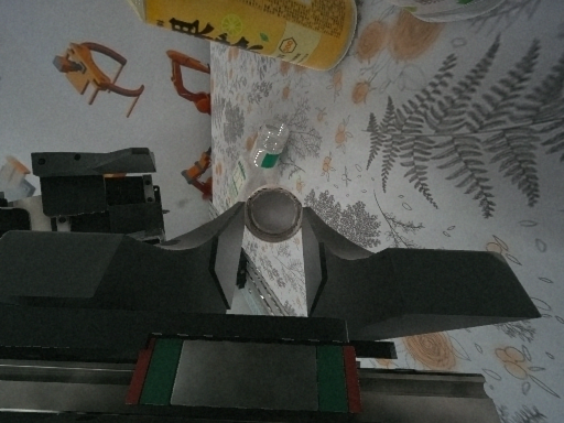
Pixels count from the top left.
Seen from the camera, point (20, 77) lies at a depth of 21 inches.
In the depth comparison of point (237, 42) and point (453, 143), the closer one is point (453, 143).
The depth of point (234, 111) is 20 inches.
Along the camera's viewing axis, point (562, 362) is 5 inches out.
